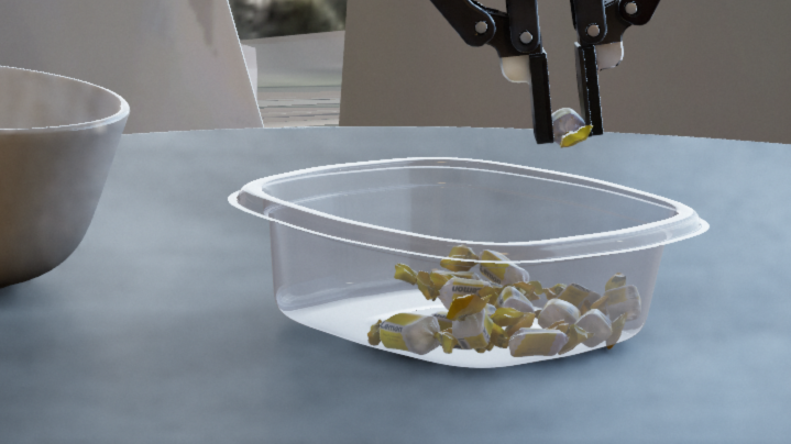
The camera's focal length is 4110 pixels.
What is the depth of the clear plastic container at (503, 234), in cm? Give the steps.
True size ≈ 16.1 cm
Edge pixels: (269, 234), (653, 289)
Size in pixels = √((653 - 269)² + (289 - 234)²) = 388 px
Distance = focal length × true size / size in pixels = 4110 × 16.1 / 388 = 170.5 cm
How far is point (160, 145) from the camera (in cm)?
207.2
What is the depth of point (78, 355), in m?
1.634
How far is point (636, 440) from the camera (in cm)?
157.5
